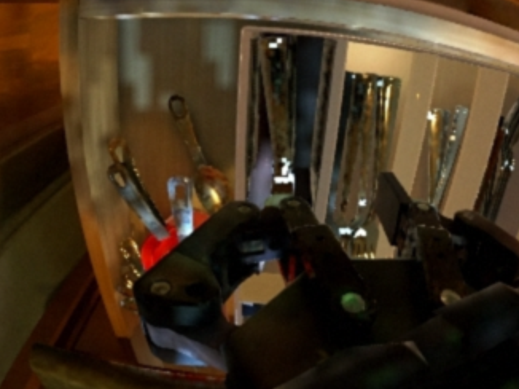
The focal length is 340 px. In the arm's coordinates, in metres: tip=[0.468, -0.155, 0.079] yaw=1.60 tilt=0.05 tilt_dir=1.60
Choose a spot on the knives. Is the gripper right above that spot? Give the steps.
Knives: at (269, 51)
Going straight down, the gripper lands at: (316, 127)
Gap right in the image ≈ -0.040 m
Gap up in the image ≈ 0.061 m
Image right, in the arm's axes = (cos(yaw), sin(yaw)) = (cos(1.60), sin(1.60)) = (-0.029, 1.000)
Image up, in the arm's axes = (-sin(yaw), cos(yaw)) = (-1.000, -0.029)
Move = gap right × image right + gap up × image up = -0.040 × (-0.029, 1.000) + 0.061 × (-1.000, -0.029) = (-0.060, -0.042) m
Target = tip + move = (0.468, -0.155) + (-0.060, -0.042) = (0.408, -0.197) m
Distance to move = √((-0.060)² + (-0.042)²) = 0.073 m
Lined up (within 0.02 m)? 0.073 ≥ 0.02, so no
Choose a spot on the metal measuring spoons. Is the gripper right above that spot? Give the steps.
Metal measuring spoons: at (210, 190)
Going straight down, the gripper lands at: (316, 127)
Gap right in the image ≈ -0.092 m
Gap up in the image ≈ -0.065 m
Image right, in the arm's axes = (cos(yaw), sin(yaw)) = (cos(1.60), sin(1.60)) = (-0.029, 1.000)
Image up, in the arm's axes = (-sin(yaw), cos(yaw)) = (-1.000, -0.029)
Move = gap right × image right + gap up × image up = -0.092 × (-0.029, 1.000) + (-0.065) × (-1.000, -0.029) = (0.068, -0.090) m
Target = tip + move = (0.468, -0.155) + (0.068, -0.090) = (0.536, -0.245) m
Distance to move = √(0.068² + (-0.090)²) = 0.113 m
Lined up (within 0.02 m)? 0.113 ≥ 0.02, so no
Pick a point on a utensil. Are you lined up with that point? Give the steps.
Utensil: at (359, 85)
Going straight down, the gripper lands at: (316, 127)
Gap right in the image ≈ 0.034 m
Gap up in the image ≈ 0.038 m
Image right, in the arm's axes = (cos(yaw), sin(yaw)) = (cos(1.60), sin(1.60)) = (-0.029, 1.000)
Image up, in the arm's axes = (-sin(yaw), cos(yaw)) = (-1.000, -0.029)
Move = gap right × image right + gap up × image up = 0.034 × (-0.029, 1.000) + 0.038 × (-1.000, -0.029) = (-0.039, 0.033) m
Target = tip + move = (0.468, -0.155) + (-0.039, 0.033) = (0.429, -0.122) m
Distance to move = √((-0.039)² + 0.033²) = 0.051 m
Lined up (within 0.02 m)? 0.051 ≥ 0.02, so no
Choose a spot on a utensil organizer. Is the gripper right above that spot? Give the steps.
Utensil organizer: at (467, 174)
Going straight down, the gripper lands at: (316, 127)
Gap right in the image ≈ 0.147 m
Gap up in the image ≈ -0.031 m
Image right, in the arm's axes = (cos(yaw), sin(yaw)) = (cos(1.60), sin(1.60)) = (-0.029, 1.000)
Image up, in the arm's axes = (-sin(yaw), cos(yaw)) = (-1.000, -0.029)
Move = gap right × image right + gap up × image up = 0.147 × (-0.029, 1.000) + (-0.031) × (-1.000, -0.029) = (0.027, 0.148) m
Target = tip + move = (0.468, -0.155) + (0.027, 0.148) = (0.495, -0.007) m
Distance to move = √(0.027² + 0.148²) = 0.150 m
Lined up (within 0.02 m)? 0.150 ≥ 0.02, so no
